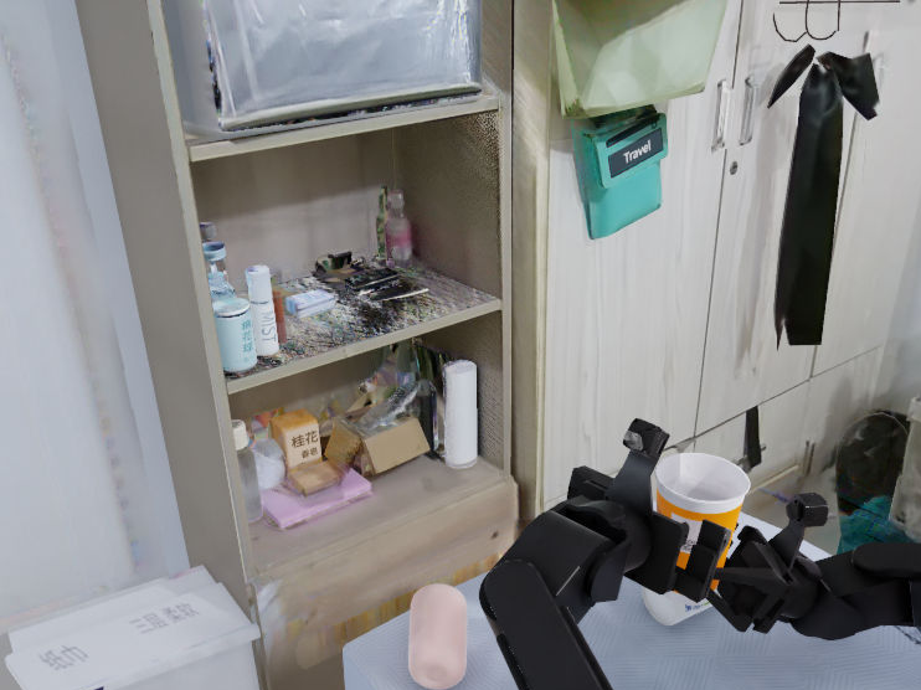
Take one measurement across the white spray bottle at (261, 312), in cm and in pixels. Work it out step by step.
Actual span: about 12.3 cm
Edge pixels: (256, 265), (267, 354)
Span in pixels = sqrt((267 - 256)^2 + (354 - 265)^2) = 90 px
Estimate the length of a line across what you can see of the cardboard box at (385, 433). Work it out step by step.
Actual span: about 17.0 cm
Edge pixels: (326, 457), (418, 420)
Span in pixels = sqrt((418 - 326)^2 + (457 - 420)^2) = 99 px
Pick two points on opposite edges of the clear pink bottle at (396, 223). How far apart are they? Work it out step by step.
Actual span: about 13.1 cm
Edge pixels: (395, 190), (399, 267)
Span in pixels = sqrt((399 - 395)^2 + (267 - 190)^2) = 77 px
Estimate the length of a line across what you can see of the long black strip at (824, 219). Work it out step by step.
Actual span: about 46.4 cm
Edge pixels: (808, 344), (846, 57)
Span in pixels = sqrt((846 - 808)^2 + (344 - 57)^2) = 290 px
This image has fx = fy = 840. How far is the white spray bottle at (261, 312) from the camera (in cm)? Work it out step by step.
Distance from the camera = focal length * actual span / span in pixels = 840 * 12.3 / 90 = 114.8 cm
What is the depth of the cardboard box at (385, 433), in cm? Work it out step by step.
Distance from the camera = focal length * actual span / span in pixels = 840 * 17.0 / 99 = 144.2 cm
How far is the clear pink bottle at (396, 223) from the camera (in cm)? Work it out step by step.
Distance from the camera = focal length * actual span / span in pixels = 840 * 13.1 / 77 = 142.9 cm
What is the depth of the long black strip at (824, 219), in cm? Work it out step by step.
Distance from the camera = focal length * actual span / span in pixels = 840 * 46.4 / 290 = 134.4 cm
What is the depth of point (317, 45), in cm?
98.9
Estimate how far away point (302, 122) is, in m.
1.017
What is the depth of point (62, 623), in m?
1.304
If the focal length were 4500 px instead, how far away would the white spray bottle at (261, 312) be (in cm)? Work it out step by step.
Distance from the camera = focal length * actual span / span in pixels = 4500 * 12.3 / 90 = 615.0 cm
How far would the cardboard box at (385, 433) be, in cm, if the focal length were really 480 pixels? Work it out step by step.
Distance from the camera = focal length * actual span / span in pixels = 480 * 17.0 / 99 = 82.4 cm
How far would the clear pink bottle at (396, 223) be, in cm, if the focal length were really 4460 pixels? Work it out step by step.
Distance from the camera = focal length * actual span / span in pixels = 4460 * 13.1 / 77 = 758.8 cm
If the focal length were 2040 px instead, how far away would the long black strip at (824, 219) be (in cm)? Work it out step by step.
Distance from the camera = focal length * actual span / span in pixels = 2040 * 46.4 / 290 = 326.4 cm
